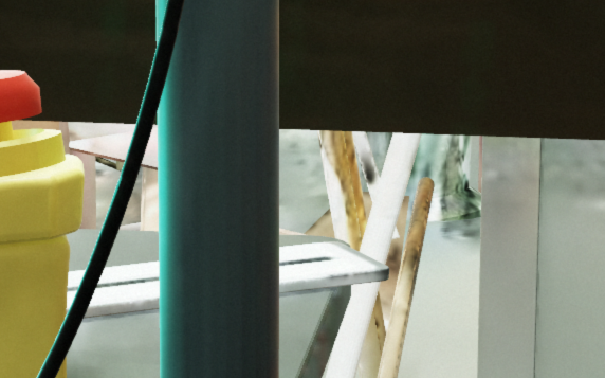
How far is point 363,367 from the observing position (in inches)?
104.12

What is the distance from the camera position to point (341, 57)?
100.6 cm

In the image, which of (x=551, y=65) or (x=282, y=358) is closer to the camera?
(x=282, y=358)

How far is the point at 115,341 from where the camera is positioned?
721 millimetres

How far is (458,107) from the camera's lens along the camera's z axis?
100.5 cm

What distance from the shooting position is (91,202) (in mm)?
2217

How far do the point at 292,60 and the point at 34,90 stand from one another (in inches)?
14.46

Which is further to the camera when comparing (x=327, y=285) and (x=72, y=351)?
(x=327, y=285)

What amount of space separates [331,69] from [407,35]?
0.035 metres

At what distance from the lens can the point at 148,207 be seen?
2.473 meters

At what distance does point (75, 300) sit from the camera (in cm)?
54.6

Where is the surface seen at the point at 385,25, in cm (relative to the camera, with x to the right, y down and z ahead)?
(3.4, -6.7, 100.1)

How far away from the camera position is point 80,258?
81.4cm

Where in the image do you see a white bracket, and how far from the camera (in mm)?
[298, 262], 795 mm

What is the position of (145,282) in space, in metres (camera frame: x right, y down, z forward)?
(-0.050, 0.029, 0.772)

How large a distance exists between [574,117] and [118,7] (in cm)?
19.3

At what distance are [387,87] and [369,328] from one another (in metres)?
1.637

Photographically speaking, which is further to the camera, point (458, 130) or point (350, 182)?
point (350, 182)
